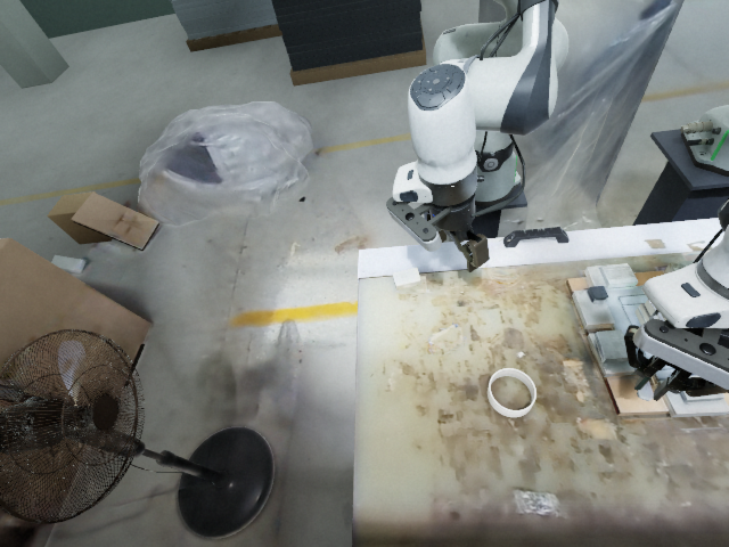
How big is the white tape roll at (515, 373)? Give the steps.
Physical span ≈ 8.7 cm
Edge pixels: (487, 392), (536, 392)
Span in the image = 536 − 487 = 49 px
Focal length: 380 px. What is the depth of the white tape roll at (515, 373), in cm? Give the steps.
Depth = focal length × physical span / span in the image = 380 × 8.7 / 49 = 67.5 cm
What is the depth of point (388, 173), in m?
2.584
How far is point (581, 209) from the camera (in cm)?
205.4
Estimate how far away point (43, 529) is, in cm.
152.9
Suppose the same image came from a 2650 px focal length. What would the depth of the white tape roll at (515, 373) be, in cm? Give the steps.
Depth = focal length × physical span / span in the image = 2650 × 8.7 / 49 = 470.5 cm
